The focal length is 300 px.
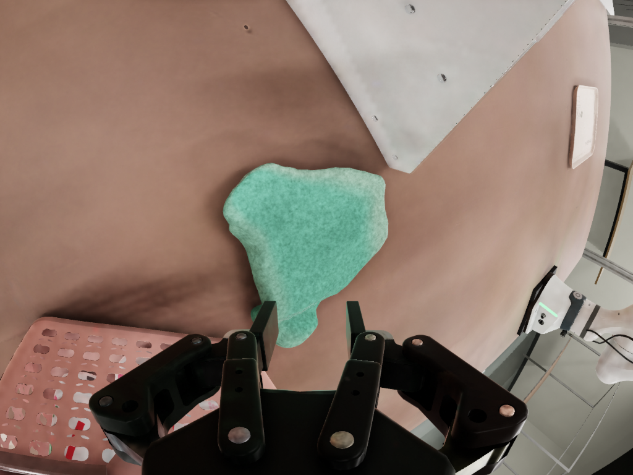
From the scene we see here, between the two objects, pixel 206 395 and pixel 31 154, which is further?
pixel 31 154

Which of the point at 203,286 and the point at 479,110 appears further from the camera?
the point at 479,110

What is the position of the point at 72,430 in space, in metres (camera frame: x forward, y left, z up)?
(0.100, 0.137, -0.108)

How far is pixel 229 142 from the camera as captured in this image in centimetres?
20.8

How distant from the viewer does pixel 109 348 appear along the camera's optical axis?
179mm

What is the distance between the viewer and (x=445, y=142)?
0.31 m

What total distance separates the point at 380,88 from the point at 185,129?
0.14 meters

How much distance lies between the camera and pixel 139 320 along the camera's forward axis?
224mm

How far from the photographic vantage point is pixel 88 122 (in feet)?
0.50

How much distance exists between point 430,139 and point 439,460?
0.642 ft

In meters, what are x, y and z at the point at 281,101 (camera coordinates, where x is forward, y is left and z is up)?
(0.213, 0.027, 0.106)

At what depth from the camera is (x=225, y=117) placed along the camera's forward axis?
7.85 inches

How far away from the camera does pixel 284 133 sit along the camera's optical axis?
22.5 cm

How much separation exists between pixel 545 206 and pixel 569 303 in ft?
1.18

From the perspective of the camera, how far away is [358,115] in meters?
0.25

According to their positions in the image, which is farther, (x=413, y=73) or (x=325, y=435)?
(x=413, y=73)

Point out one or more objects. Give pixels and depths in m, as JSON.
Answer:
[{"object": "beige tray", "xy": [584, 115], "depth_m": 0.529}, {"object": "green cloth", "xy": [332, 240], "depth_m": 0.255}]

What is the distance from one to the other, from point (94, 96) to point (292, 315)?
239mm
